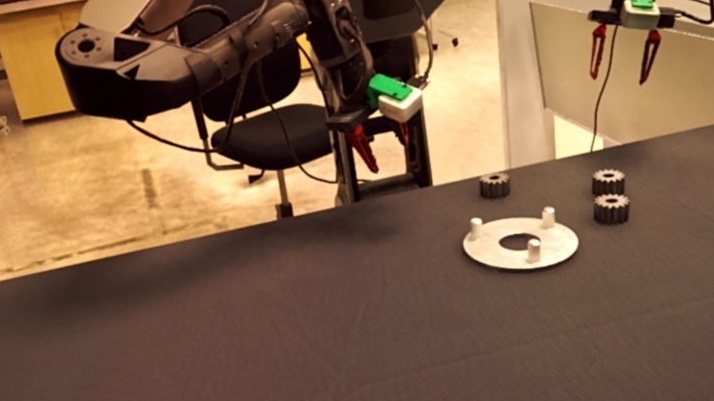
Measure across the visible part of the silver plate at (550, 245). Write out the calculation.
Actual size ≈ 13.9 cm
Edges: (463, 252), (574, 235)
Size in the image = √((574 − 463)² + (252 − 235)²) = 112 px
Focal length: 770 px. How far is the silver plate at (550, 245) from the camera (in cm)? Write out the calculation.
Distance = focal length × actual size / size in the image = 770 × 13.9 / 112 = 95.6 cm
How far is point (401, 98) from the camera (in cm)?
92.8
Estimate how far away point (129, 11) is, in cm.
85.0
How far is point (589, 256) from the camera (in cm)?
91.3
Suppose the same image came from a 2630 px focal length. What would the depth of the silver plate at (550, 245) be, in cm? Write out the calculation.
Distance = focal length × actual size / size in the image = 2630 × 13.9 / 112 = 326.4 cm
